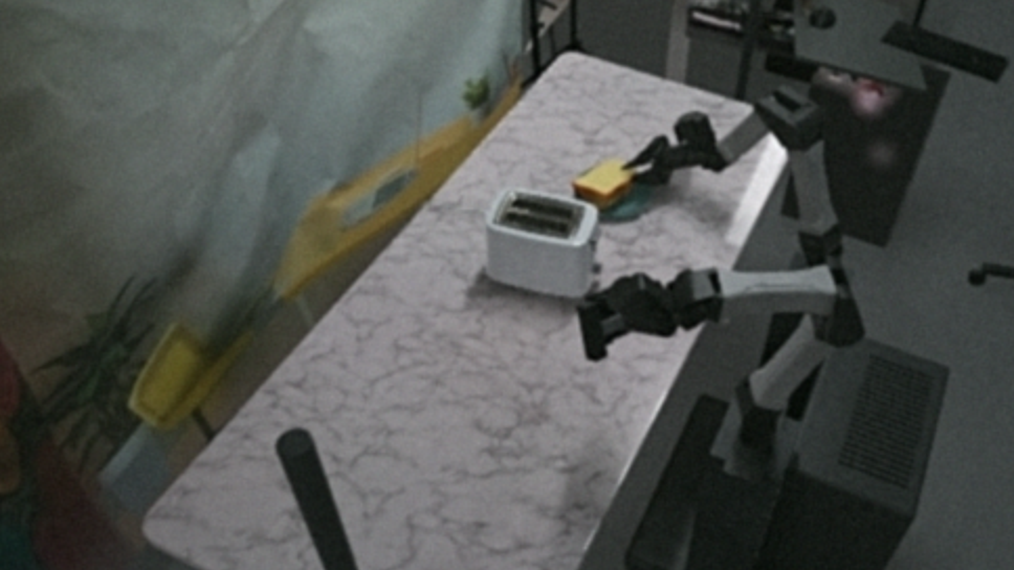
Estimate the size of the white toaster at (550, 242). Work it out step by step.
Actual span ~ 24.5 cm
Edges: (486, 232), (598, 251)
Span in pixels = sqrt((598 - 486)**2 + (251 - 232)**2) = 114 px
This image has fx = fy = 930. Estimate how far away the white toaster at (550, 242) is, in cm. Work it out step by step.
Distance from the camera = focal length * actual span / span in pixels = 930 * 24.5 / 114 = 199.9 cm
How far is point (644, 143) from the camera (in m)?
2.334
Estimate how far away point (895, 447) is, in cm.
186.6
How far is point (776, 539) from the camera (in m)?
2.013
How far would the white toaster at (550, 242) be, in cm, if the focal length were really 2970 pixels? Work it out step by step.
Distance from the camera = focal length * actual span / span in pixels = 2970 * 24.5 / 114 = 638.3 cm
